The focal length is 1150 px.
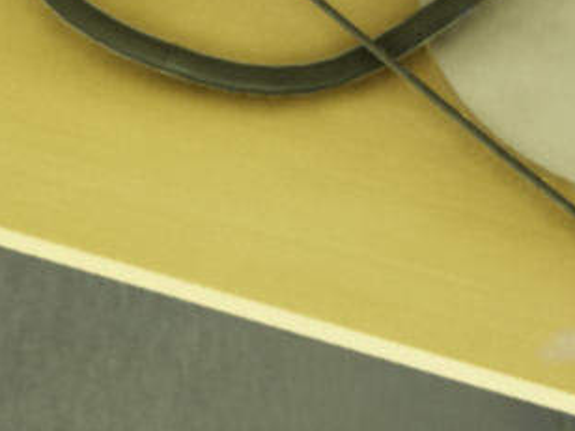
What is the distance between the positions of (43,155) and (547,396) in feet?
0.71

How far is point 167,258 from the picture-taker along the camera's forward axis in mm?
443

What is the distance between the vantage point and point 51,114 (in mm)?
469

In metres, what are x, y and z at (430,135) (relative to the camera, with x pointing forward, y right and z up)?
(0.475, 0.058, 0.033)

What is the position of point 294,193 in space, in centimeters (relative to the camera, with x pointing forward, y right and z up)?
(45.9, 0.3, 0.9)

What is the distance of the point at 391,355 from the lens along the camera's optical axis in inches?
17.51

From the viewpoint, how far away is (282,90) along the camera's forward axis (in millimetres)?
471

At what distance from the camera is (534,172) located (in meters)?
0.47

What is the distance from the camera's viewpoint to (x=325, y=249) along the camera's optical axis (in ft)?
1.47

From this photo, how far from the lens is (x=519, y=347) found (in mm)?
436

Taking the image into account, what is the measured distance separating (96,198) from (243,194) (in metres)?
0.06

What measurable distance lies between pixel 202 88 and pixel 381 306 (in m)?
0.12

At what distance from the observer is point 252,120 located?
1.552ft

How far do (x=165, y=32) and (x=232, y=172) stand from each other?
2.93 inches

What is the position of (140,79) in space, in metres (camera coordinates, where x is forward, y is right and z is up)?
(0.479, -0.062, 0.057)

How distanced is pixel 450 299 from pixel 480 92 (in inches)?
3.59

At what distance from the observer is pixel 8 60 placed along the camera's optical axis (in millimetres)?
479

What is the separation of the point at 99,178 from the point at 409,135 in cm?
12.8
